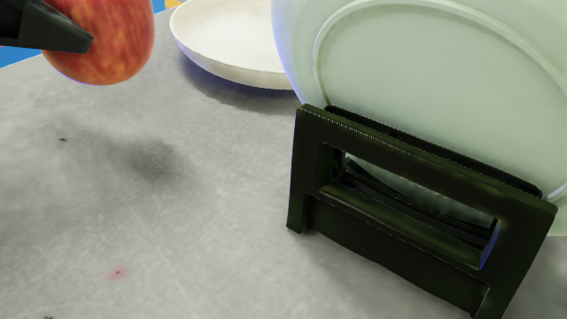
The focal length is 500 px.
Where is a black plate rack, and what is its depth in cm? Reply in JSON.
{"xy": [368, 204], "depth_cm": 25.1}
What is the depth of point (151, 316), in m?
0.23
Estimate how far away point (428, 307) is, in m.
0.25
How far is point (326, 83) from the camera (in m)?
0.24
